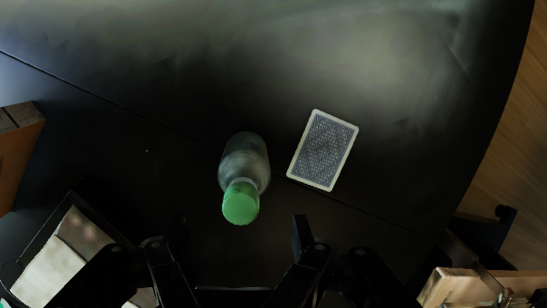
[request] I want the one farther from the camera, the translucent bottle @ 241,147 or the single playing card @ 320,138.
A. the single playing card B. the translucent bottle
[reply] A.
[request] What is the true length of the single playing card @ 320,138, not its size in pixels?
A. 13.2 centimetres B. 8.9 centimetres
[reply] B.
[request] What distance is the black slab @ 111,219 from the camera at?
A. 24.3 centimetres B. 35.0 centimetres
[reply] B.
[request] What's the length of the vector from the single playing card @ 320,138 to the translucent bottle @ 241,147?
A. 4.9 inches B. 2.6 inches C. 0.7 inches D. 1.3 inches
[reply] A.
